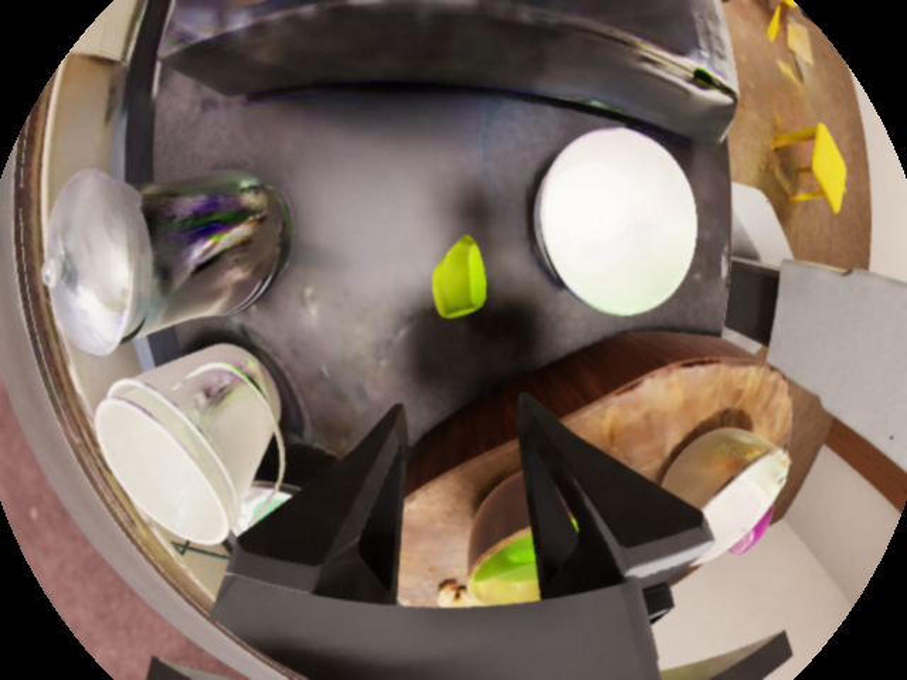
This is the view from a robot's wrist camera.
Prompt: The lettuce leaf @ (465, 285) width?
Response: 4 cm

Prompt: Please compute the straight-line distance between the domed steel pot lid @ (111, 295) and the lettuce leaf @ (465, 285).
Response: 21 cm

